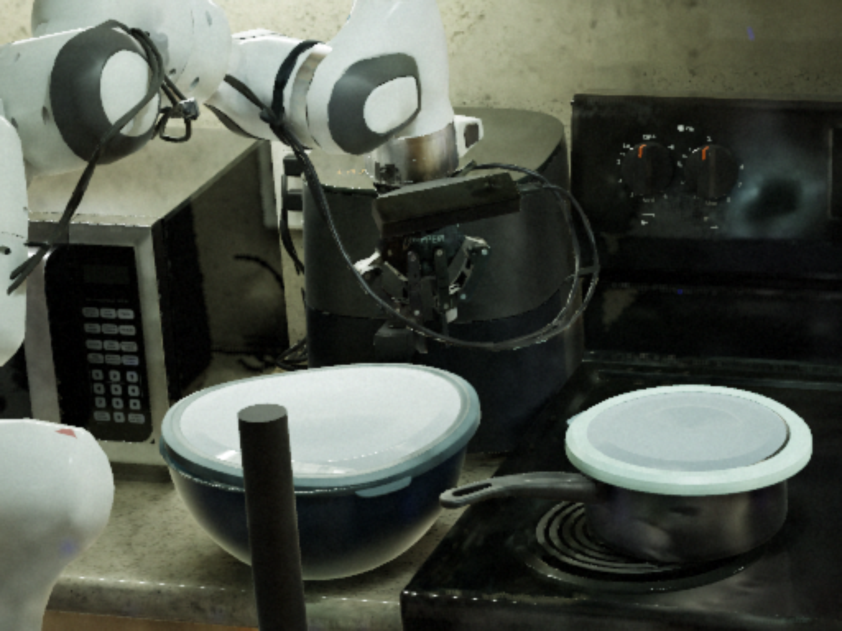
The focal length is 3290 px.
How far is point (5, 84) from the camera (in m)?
2.591
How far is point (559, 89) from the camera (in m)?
3.452
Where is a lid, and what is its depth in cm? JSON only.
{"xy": [359, 401], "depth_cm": 310.1}
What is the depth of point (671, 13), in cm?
338.0
